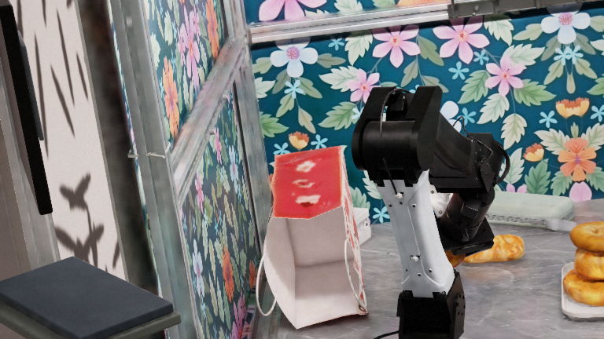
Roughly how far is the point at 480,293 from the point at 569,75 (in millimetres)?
542

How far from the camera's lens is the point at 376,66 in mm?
2713

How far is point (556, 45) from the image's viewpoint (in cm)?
269.1

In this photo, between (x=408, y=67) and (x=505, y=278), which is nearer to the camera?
(x=505, y=278)

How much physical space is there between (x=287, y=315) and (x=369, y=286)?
0.201 m

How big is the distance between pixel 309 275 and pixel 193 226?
0.433m

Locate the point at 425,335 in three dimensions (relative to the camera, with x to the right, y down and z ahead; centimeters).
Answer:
(16.8, 22.7, 200.0)

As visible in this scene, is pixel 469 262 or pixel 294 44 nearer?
pixel 469 262

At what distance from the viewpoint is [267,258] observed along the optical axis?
2334mm

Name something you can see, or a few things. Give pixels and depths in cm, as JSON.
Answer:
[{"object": "dark rectangular slab", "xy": [73, 314], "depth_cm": 150.3}]

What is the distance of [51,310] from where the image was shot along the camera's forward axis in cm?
152.2

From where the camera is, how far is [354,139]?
187.9 cm

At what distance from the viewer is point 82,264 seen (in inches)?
64.70

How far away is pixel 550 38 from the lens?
2688 millimetres

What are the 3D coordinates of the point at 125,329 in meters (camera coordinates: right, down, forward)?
(-0.177, 0.161, 1.470)

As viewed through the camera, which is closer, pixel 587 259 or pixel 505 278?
pixel 587 259

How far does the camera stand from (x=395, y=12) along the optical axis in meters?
2.646

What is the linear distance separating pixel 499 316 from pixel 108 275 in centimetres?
86.0
